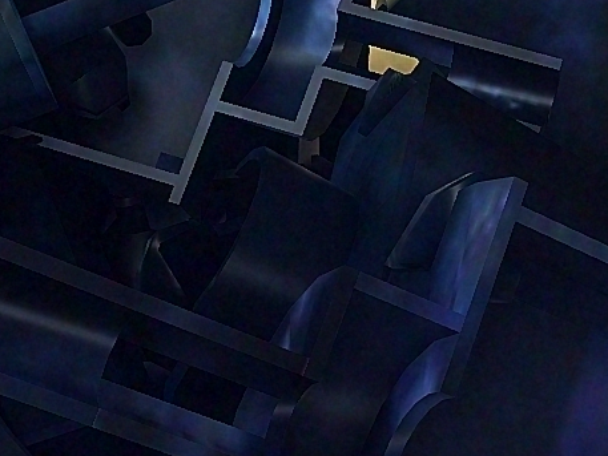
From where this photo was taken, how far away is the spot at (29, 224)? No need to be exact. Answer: 22 centimetres.
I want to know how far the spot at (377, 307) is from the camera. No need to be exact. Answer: 15 centimetres.
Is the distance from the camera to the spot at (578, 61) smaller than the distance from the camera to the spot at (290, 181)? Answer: Nope.
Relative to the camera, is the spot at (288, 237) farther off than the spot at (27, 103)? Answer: Nope.
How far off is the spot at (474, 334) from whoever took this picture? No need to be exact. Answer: 15 centimetres.
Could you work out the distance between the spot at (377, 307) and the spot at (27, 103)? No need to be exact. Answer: 10 centimetres.
